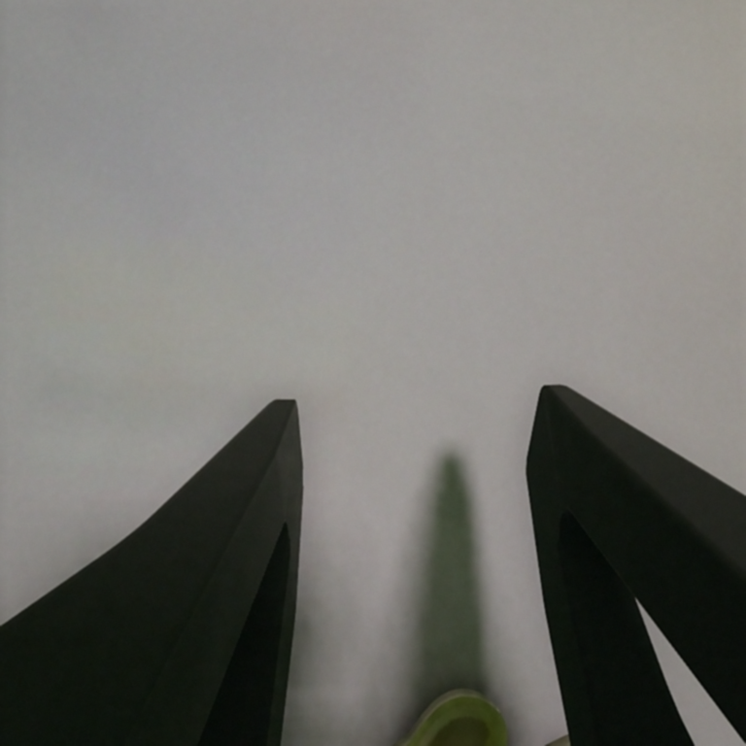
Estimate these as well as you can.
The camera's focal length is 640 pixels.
Ignoring sideways offset, the point at [304, 186] is ahead of the fingertips along the tool axis by 59 mm.
To reach the point at [281, 366], the hand has to go left.
The approach-axis offset between the TCP and the point at [281, 366] is 34 mm.
The off-center distance of the point at [304, 186] from the gripper centerline is 18 mm left.
Measured from the fingertips, the point at [262, 166] is 69 mm away.
